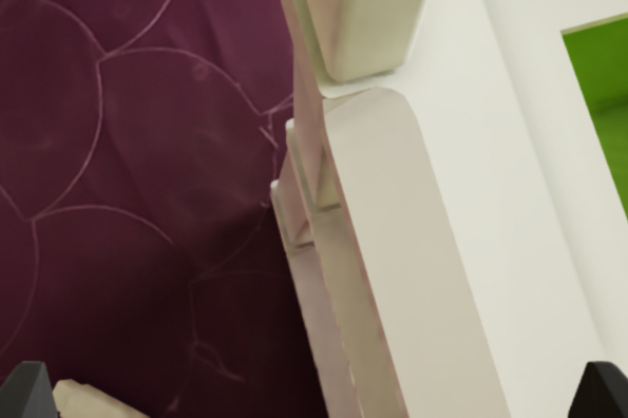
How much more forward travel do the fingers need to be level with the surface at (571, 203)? About 9.6 cm.
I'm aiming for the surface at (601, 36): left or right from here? Right.
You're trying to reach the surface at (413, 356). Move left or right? Right.
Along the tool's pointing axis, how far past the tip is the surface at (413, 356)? About 6.3 cm.
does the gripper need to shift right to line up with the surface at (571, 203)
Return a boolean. True
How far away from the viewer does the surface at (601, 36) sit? About 34.9 cm.
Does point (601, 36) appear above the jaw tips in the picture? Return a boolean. True.
